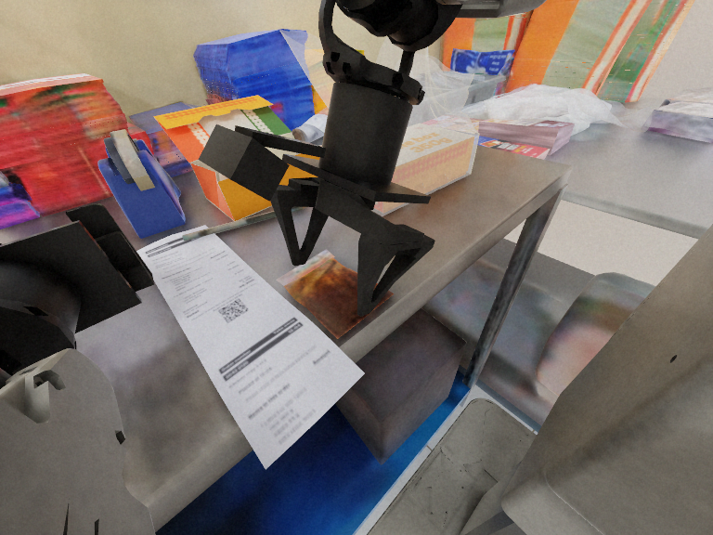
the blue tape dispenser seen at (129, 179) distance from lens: 326 mm
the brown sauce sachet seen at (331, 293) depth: 250 mm
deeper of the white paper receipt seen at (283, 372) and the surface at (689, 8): the surface at (689, 8)
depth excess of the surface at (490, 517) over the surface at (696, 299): 243 mm
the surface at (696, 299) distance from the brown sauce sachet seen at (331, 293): 219 mm
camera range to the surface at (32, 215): 411 mm
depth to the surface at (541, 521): 224 mm
